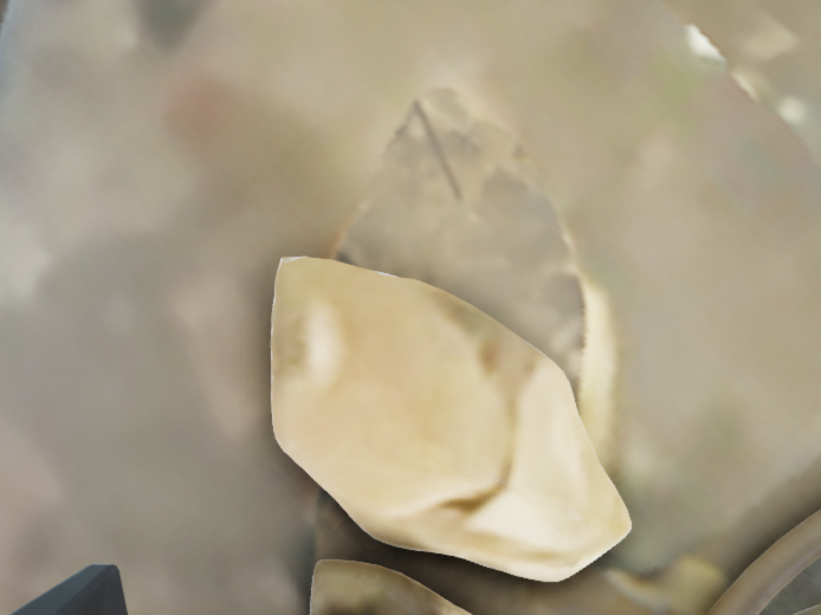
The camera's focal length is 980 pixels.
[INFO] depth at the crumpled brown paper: 0.166 m
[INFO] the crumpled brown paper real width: 0.061 m
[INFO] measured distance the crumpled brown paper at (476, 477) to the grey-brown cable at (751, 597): 0.054 m
